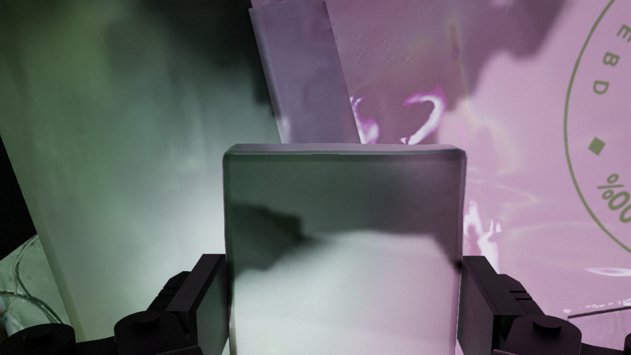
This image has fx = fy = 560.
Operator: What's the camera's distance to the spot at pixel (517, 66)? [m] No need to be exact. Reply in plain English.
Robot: The spot at pixel (517, 66) sits 0.23 m from the camera.
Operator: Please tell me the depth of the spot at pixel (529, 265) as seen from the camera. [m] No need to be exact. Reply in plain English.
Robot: Looking through the camera, the spot at pixel (529, 265) is about 0.26 m away.
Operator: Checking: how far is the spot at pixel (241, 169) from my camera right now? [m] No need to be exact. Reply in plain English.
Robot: The spot at pixel (241, 169) sits 0.14 m from the camera.
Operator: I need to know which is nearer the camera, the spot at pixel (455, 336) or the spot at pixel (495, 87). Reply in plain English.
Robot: Between the spot at pixel (455, 336) and the spot at pixel (495, 87), the one that comes first in depth is the spot at pixel (455, 336).
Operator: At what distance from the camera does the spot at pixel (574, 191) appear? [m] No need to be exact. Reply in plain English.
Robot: From where the picture was taken, the spot at pixel (574, 191) is about 0.25 m away.
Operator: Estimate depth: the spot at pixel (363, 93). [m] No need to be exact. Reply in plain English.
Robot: The estimated depth of the spot at pixel (363, 93) from the camera is 0.23 m.
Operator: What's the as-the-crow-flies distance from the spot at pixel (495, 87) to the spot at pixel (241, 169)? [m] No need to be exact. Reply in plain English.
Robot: distance from the spot at pixel (495, 87) to the spot at pixel (241, 169) is roughly 0.14 m
